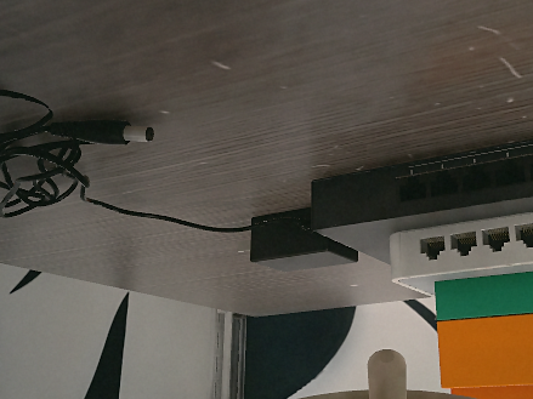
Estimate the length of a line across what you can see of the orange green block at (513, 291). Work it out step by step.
True size ≈ 1.8 cm
Edges: (513, 272), (514, 315)
Apparent size = √((514 - 513)² + (315 - 272)²) = 43 px
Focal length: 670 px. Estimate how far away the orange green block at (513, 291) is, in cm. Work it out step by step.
Distance from the camera = focal length · true size / apparent size = 670 · 1.8 / 43 = 28.0 cm
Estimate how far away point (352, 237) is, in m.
0.32
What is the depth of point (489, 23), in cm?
19.4
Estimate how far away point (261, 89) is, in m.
0.23
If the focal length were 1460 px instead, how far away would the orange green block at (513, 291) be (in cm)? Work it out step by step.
Distance from the camera = focal length · true size / apparent size = 1460 · 1.8 / 43 = 61.1 cm
